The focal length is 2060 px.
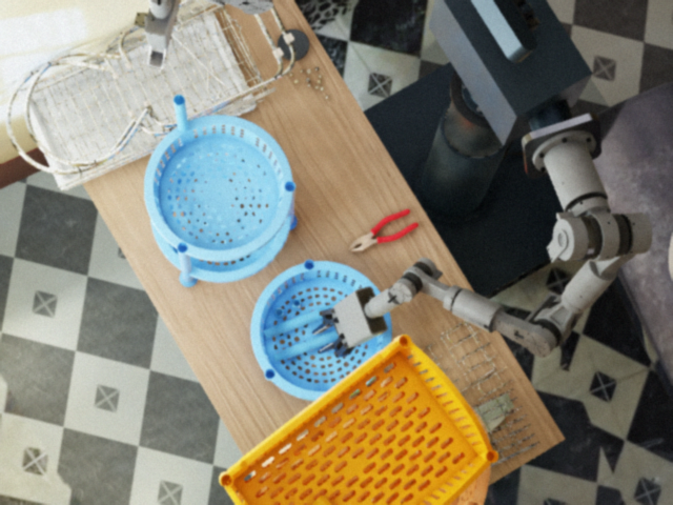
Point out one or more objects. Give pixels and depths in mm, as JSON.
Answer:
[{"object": "red handled pliers", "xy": [364, 239], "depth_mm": 4362}, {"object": "orange crate", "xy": [237, 479], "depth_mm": 3865}, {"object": "blue tube", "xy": [293, 349], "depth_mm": 4297}]

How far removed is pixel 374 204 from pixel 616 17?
3.849 feet

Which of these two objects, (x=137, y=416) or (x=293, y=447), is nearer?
(x=293, y=447)

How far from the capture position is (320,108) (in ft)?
14.519

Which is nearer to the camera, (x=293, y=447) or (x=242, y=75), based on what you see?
(x=293, y=447)

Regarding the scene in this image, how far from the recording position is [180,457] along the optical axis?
498.8cm

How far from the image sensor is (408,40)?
17.103 feet

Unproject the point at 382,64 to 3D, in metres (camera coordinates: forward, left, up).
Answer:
(5.198, -0.115, 0.473)

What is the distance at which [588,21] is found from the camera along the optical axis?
523.9cm

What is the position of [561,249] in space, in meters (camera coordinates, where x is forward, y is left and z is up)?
(3.628, -0.395, 0.005)

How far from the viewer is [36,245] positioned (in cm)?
507.7

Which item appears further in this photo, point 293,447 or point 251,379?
point 251,379

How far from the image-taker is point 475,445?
3894mm

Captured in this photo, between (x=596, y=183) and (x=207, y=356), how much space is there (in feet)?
3.388

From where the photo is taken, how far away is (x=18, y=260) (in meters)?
5.068

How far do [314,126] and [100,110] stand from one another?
0.458 meters

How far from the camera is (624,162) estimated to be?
4518 millimetres

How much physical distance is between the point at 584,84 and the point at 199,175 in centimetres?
82.6
